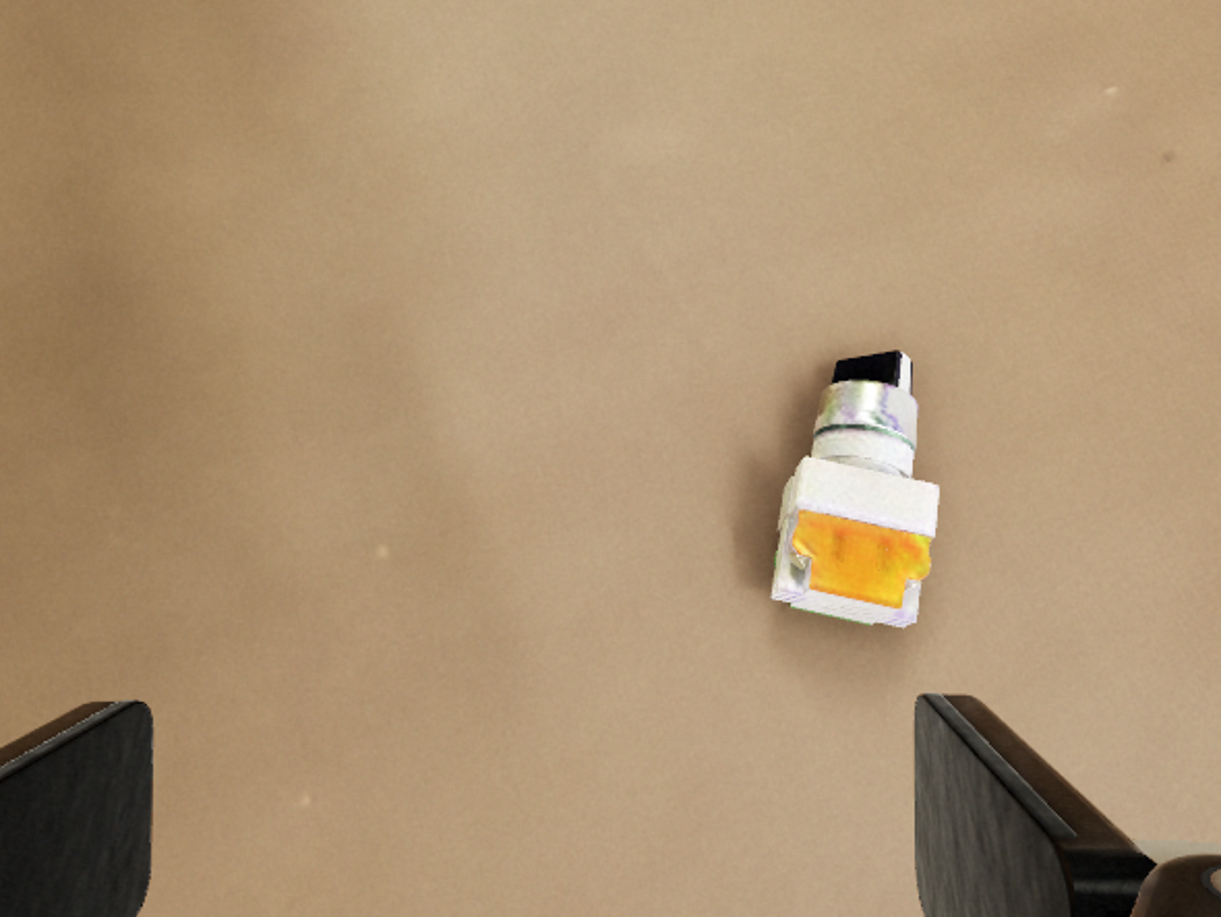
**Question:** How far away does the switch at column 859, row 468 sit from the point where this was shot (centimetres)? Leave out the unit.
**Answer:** 24.4

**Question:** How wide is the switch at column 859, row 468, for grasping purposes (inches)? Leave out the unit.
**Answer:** 1.5

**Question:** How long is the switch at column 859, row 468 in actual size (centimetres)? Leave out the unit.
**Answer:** 7.6

